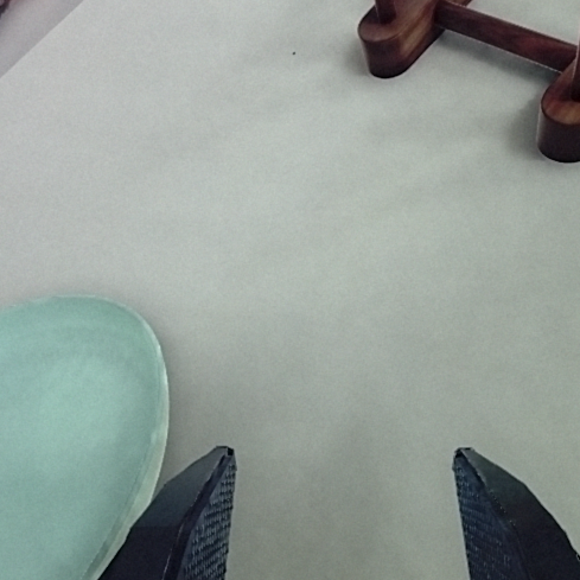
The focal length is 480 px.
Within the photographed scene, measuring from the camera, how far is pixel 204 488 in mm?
72

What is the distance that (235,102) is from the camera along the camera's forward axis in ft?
0.90

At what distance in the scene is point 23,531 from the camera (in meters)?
0.16

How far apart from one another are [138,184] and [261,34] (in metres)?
0.11

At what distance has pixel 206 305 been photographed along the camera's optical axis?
218 millimetres

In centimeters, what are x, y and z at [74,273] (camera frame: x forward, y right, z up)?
(25.9, -10.6, 0.4)

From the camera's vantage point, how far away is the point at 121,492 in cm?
15.7

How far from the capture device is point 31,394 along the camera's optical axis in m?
0.22

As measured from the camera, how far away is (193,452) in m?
0.19

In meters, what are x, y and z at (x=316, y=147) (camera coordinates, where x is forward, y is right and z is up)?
(0.237, 0.014, 0.062)

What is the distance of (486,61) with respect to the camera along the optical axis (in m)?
0.22

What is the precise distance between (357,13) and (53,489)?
0.26 meters

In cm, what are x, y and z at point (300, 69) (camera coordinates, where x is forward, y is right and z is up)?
(26.6, 0.8, 10.7)

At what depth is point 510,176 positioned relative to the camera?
0.626 ft

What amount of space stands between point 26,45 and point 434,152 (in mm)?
317
